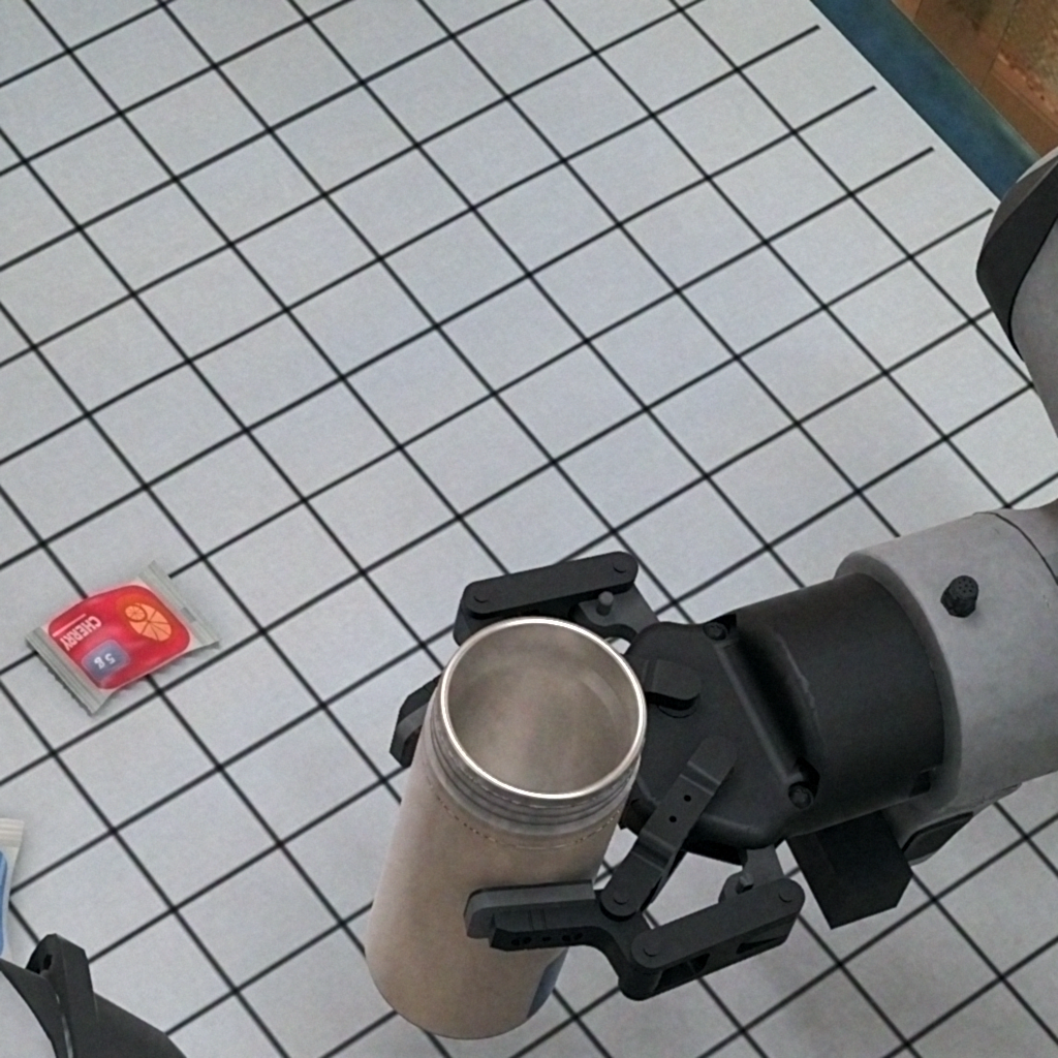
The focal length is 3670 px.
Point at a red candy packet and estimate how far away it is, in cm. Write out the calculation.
Pixel: (84, 653)
Edges: (58, 674), (188, 599)
Apparent span = √((188 − 58)² + (674 − 599)²) = 150 px
True span ≈ 5.8 cm
Depth = focal length × true span / apparent span = 3670 × 5.8 / 150 = 141.9 cm
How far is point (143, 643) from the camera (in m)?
1.355
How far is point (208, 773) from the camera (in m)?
1.341
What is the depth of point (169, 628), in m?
1.363
